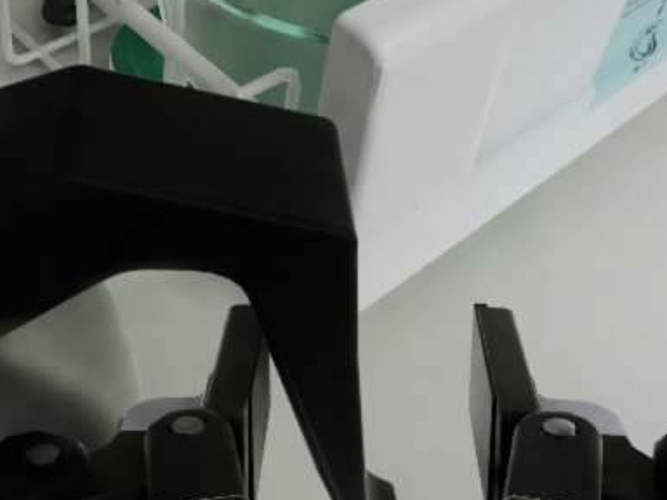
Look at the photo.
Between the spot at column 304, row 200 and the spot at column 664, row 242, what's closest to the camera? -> The spot at column 304, row 200
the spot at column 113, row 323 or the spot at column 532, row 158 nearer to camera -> The spot at column 113, row 323
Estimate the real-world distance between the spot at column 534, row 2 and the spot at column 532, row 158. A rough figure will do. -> 0.07 m
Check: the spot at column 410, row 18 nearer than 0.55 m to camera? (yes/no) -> Yes
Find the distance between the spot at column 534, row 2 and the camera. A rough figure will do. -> 0.26 m
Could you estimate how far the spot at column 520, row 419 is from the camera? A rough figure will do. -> 0.16 m
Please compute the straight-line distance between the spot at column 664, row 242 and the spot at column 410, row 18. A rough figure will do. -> 0.19 m
